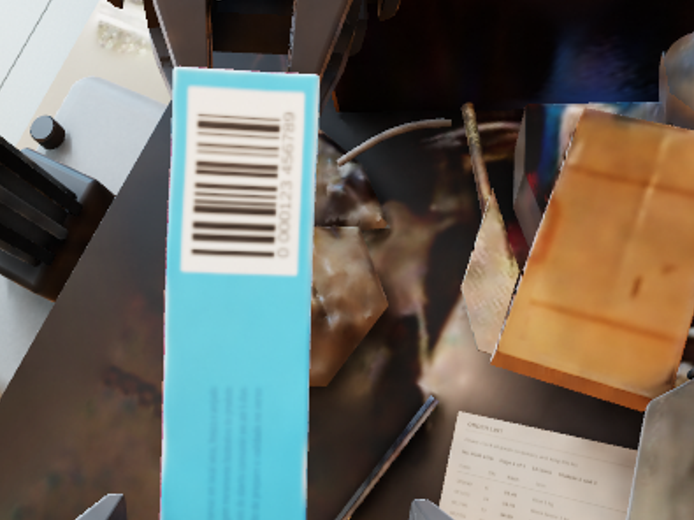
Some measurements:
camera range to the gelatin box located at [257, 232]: 4.7 inches
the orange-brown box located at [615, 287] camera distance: 16.6 inches
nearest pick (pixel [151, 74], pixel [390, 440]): pixel [390, 440]
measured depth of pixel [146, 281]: 22.0 inches
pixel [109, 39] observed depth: 48.1 inches
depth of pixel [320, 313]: 19.2 inches
